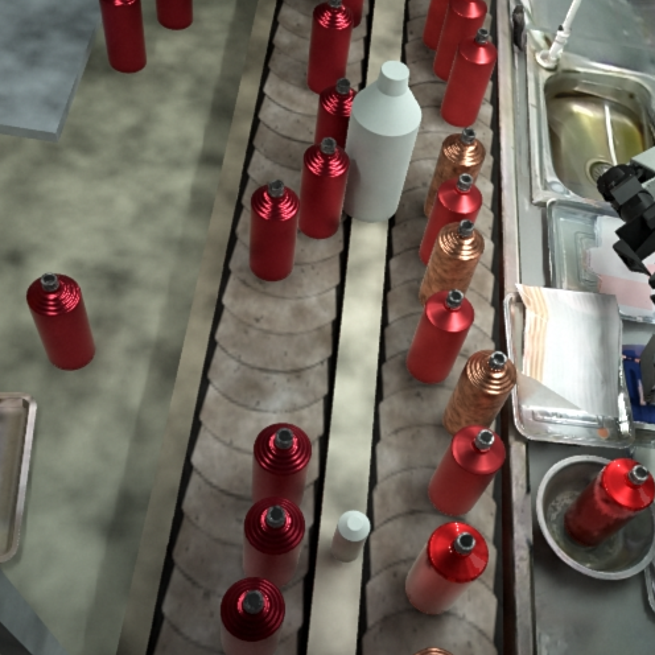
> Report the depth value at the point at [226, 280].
~1.46 m.
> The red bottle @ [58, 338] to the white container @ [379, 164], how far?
~0.60 m.
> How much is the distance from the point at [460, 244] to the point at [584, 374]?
~0.33 m.
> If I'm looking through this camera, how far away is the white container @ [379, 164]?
~1.42 m.
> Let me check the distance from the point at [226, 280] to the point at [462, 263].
~0.42 m.
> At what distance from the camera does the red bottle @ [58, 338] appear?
~1.31 m.
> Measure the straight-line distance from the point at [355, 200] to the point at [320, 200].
~0.09 m.
